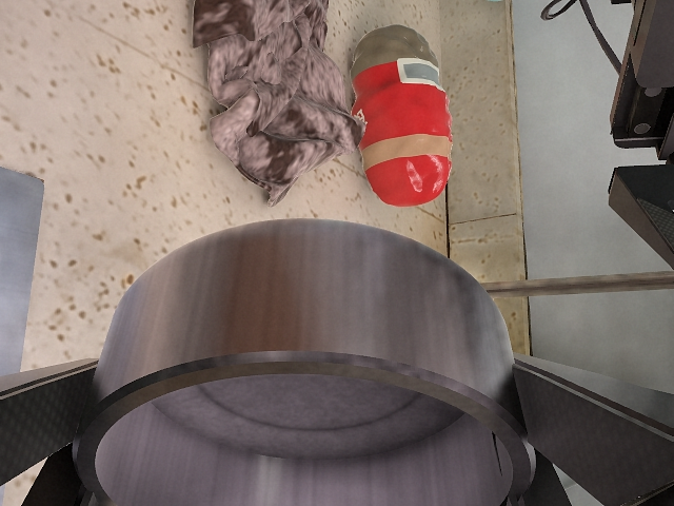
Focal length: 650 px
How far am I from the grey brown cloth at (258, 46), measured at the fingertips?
Measured from the fingertips, the grey brown cloth at (258, 46) is 0.378 m away.
